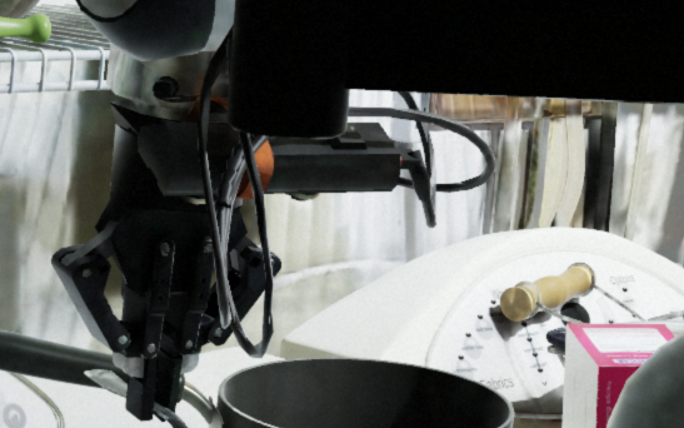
Between point x=625, y=112 and point x=627, y=285, which is at greater depth? point x=625, y=112
Between point x=477, y=168 and point x=564, y=289, which is at greater depth? point x=477, y=168
Between point x=618, y=120 and point x=478, y=179, which is at greater depth? point x=618, y=120
If I drew a straight line from point x=627, y=285 to point x=477, y=168, how long would it be? 0.42 meters
Can you estimate how far point x=625, y=112 is from point x=478, y=179? 1.29 meters
Depth of point x=468, y=36 from the viewer? 0.59 meters
